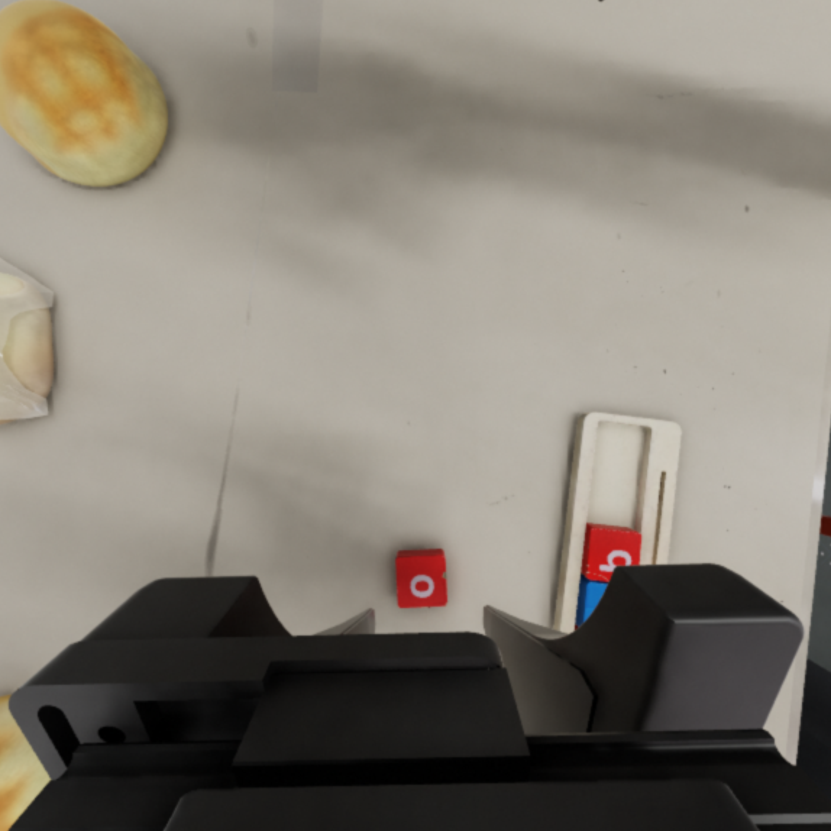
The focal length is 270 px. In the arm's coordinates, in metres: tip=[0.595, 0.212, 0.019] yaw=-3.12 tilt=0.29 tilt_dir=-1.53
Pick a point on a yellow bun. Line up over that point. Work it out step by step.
Yellow bun: at (80, 64)
Going straight down, the gripper lands at: (427, 578)
Error right in the image ≈ -0.189 m
Error up in the image ≈ 0.308 m
Image right, in the arm's axes = (cos(yaw), sin(yaw)) = (cos(-3.12), sin(-3.12)) = (-1.000, -0.022)
Image up, in the arm's axes = (-sin(yaw), cos(yaw)) = (0.022, -1.000)
Move = error right × image right + error up × image up = -0.189 × (-1.000, -0.022) + 0.308 × (0.022, -1.000) = (0.196, -0.304) m
New position = tip + move = (0.595, 0.212) + (0.196, -0.304) = (0.791, -0.092) m
Distance to move = √(0.196² + (-0.304)²) = 0.362 m
Lined up to begin with (within 0.02 m)? 0.362 ≥ 0.02, so no
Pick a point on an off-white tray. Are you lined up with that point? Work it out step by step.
Off-white tray: at (613, 448)
Going straight down, the gripper lands at: (427, 578)
Error right in the image ≈ 0.124 m
Error up in the image ≈ 0.076 m
Image right, in the arm's axes = (cos(yaw), sin(yaw)) = (cos(-3.12), sin(-3.12)) = (-1.000, -0.022)
Image up, in the arm's axes = (-sin(yaw), cos(yaw)) = (0.022, -1.000)
Move = error right × image right + error up × image up = 0.124 × (-1.000, -0.022) + 0.076 × (0.022, -1.000) = (-0.122, -0.079) m
New position = tip + move = (0.595, 0.212) + (-0.122, -0.079) = (0.473, 0.133) m
Distance to move = √((-0.122)² + (-0.079)²) = 0.145 m
Lined up (within 0.02 m)? 0.145 ≥ 0.02, so no
